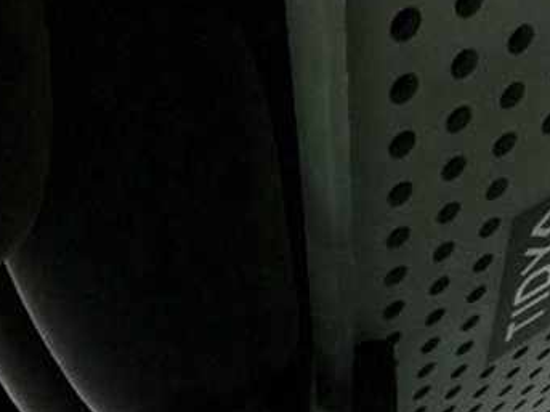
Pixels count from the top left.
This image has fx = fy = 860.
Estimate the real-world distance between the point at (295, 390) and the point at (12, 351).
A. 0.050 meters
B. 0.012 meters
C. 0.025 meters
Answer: A.
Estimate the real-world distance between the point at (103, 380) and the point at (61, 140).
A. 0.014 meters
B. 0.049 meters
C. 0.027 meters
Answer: B.
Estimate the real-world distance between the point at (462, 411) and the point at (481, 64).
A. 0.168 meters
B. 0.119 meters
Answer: B.
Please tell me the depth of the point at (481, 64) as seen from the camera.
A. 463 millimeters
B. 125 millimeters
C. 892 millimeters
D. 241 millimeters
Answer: B.
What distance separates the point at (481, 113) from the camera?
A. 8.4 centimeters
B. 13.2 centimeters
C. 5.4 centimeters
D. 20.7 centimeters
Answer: B.
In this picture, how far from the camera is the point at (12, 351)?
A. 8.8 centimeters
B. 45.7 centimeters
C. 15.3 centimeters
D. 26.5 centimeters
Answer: C.
